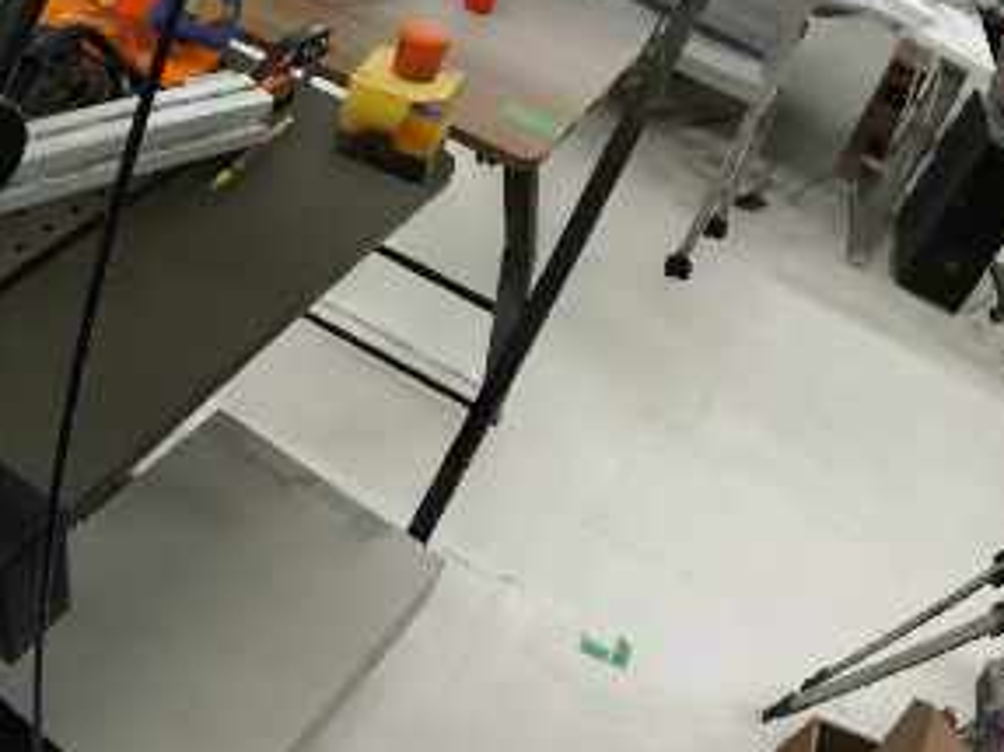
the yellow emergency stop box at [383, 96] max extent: 118 millimetres
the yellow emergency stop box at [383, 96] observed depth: 721 millimetres
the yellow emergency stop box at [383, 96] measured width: 78 millimetres
